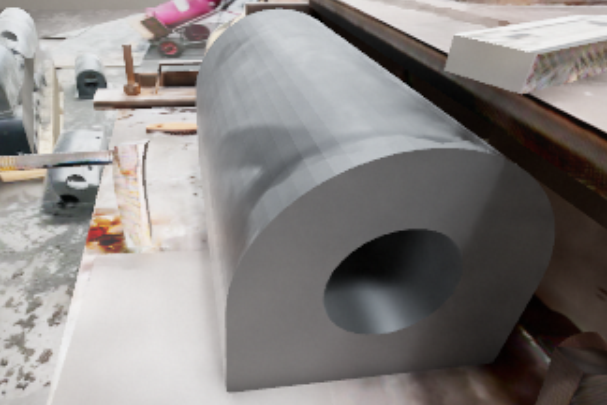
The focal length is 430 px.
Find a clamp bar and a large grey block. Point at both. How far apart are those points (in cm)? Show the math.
Clamp bar: at (160, 98), depth ≈ 60.1 cm
Large grey block: at (386, 270), depth ≈ 26.6 cm
Offset in the image plane ≈ 29.3 cm
Depth offset = 60.1 - 26.6 = 33.5 cm
Distance = √(offset in the image plane² + depth offset²) = √(29.3² + 33.5²) = 44.5 cm
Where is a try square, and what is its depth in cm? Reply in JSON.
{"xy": [583, 51], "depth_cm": 16.5}
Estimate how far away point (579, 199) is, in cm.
41.3
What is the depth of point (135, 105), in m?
0.600
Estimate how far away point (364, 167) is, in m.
0.169
